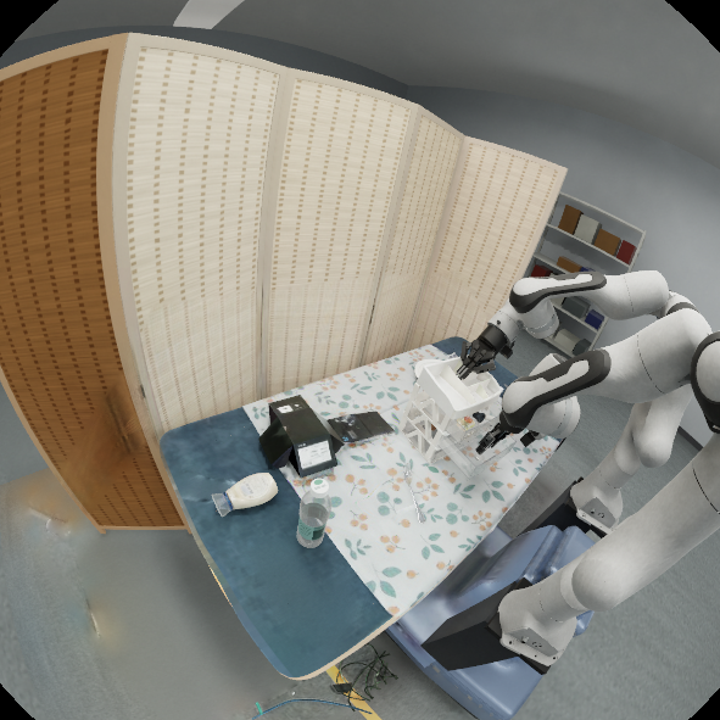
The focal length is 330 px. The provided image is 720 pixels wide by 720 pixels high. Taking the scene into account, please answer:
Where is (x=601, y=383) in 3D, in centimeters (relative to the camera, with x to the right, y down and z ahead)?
(37.2, 3.3, 41.3)

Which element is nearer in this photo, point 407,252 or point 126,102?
point 126,102

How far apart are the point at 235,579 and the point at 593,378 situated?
2.483ft

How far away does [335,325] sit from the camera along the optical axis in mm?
1326

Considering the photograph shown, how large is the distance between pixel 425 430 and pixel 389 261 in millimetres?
733

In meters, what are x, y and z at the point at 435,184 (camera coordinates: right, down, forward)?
(0.336, -0.789, 1.311)

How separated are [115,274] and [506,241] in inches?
60.84

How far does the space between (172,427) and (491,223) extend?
5.209ft

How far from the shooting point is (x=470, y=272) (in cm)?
157.5

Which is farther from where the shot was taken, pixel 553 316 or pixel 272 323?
pixel 272 323

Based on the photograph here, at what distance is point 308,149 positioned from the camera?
852 mm

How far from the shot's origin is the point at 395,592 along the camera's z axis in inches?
22.74

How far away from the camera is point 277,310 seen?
113.1 centimetres

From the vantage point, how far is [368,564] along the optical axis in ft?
2.058

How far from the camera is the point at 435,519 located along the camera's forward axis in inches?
29.62

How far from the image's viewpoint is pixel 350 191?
3.323 ft

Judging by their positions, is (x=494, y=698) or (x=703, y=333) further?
(x=494, y=698)
